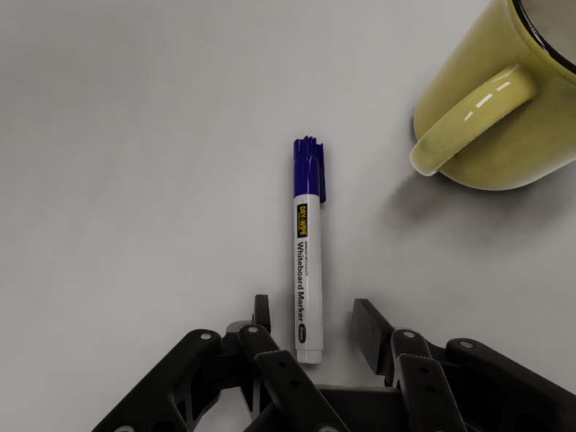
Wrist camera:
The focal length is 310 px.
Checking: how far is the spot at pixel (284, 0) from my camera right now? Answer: ~25.5 cm
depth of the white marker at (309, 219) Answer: ~17.9 cm
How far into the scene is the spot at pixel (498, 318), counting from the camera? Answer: ~18.9 cm
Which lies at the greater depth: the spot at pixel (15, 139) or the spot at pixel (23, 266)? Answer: the spot at pixel (15, 139)
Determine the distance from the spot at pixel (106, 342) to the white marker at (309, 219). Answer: ~13.6 cm
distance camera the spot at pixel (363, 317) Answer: ~15.2 cm
